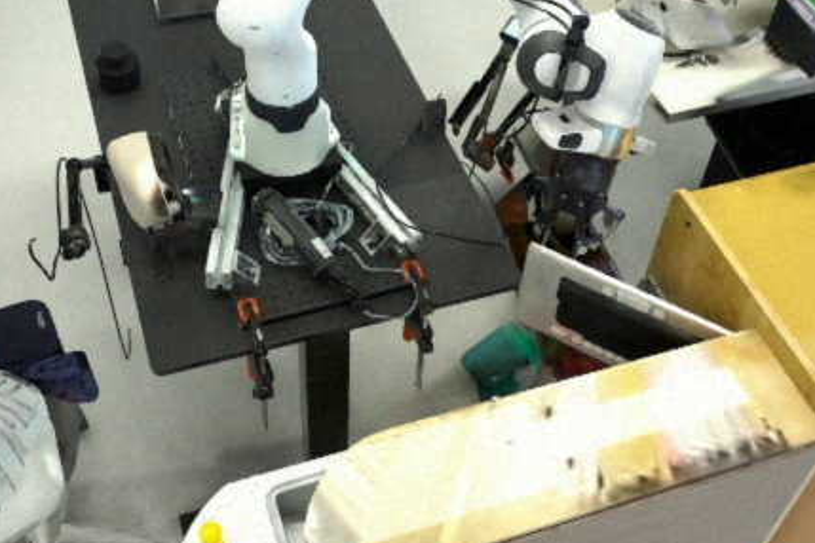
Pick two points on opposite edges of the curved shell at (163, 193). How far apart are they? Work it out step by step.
Actual size ≈ 20.3 cm
Endpoints: (109, 144), (206, 231)
Size in pixels = √((206 - 109)² + (231 - 144)²) = 130 px
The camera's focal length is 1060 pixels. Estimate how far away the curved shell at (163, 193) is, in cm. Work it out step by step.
Distance from the camera = focal length · actual size / size in pixels = 1060 · 20.3 / 130 = 165.5 cm
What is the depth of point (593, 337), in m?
1.478
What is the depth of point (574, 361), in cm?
239.7
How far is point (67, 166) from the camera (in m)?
1.582
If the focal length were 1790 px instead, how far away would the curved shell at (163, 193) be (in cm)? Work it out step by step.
Distance from the camera = focal length · actual size / size in pixels = 1790 · 20.3 / 130 = 279.5 cm
